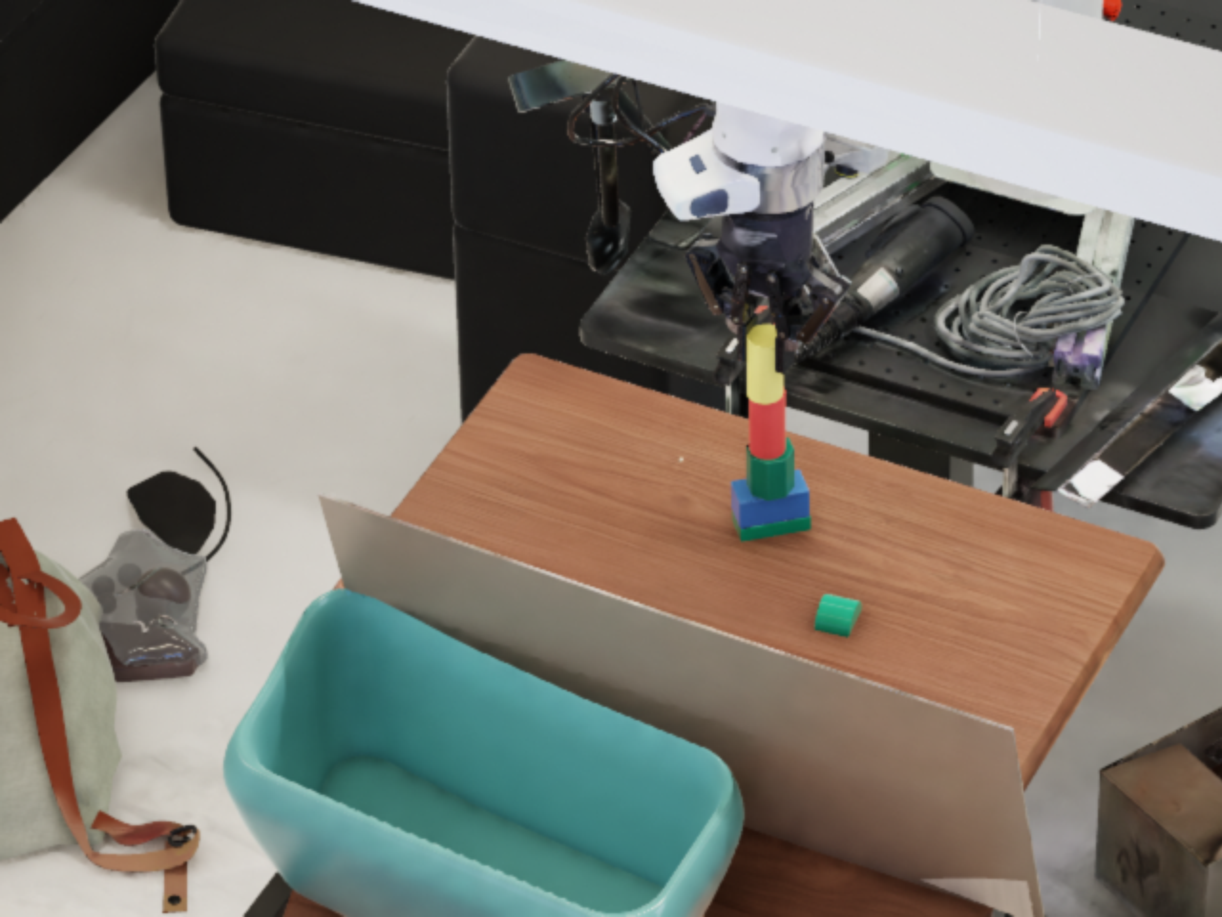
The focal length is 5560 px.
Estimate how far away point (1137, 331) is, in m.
4.873
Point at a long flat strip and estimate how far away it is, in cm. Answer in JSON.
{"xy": [1163, 409], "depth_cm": 476.7}
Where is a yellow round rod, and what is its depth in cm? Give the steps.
Location: (764, 354)
Edge pixels: (764, 324), (764, 404)
Size in pixels = 404 - 324 = 80 px
Actual size ≈ 6.7 cm
Distance from the camera = focal length · actual size / size in pixels = 5560 · 6.7 / 80 = 465.6 cm
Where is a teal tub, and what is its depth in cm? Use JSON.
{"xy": [377, 759], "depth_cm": 460.5}
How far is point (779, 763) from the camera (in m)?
4.414
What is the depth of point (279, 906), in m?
4.502
